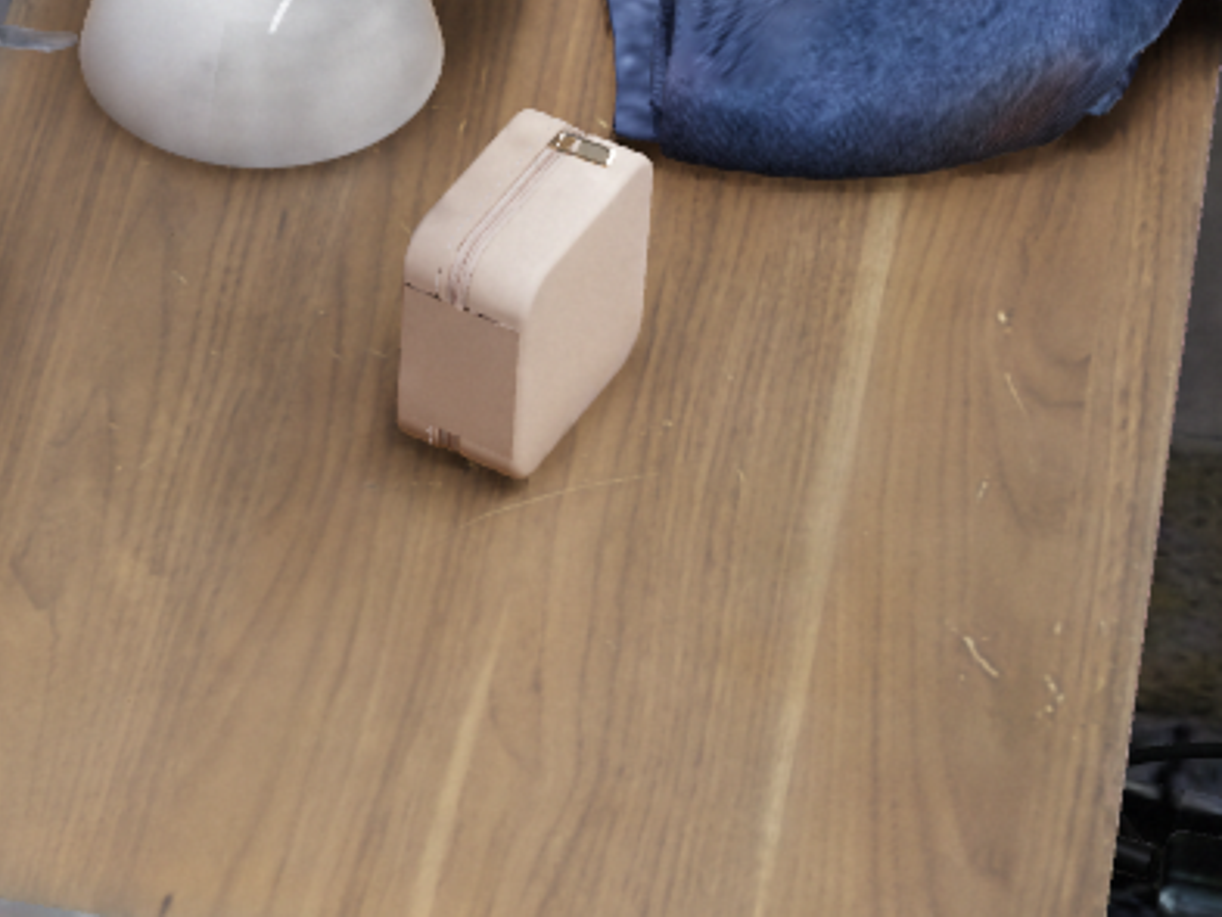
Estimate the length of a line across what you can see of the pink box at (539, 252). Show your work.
Actual size ≈ 12.1 cm
Opposite edges: (455, 450), (588, 137)
Apparent size = √((588 − 455)² + (450 − 137)²) = 340 px
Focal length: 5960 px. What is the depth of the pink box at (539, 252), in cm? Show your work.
Depth = focal length × actual size / apparent size = 5960 × 12.1 / 340 = 212.1 cm
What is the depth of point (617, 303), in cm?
212.5
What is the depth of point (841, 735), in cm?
201.7
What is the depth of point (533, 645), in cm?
205.3
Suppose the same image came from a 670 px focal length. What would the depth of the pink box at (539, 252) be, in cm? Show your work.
Depth = focal length × actual size / apparent size = 670 × 12.1 / 340 = 23.8 cm
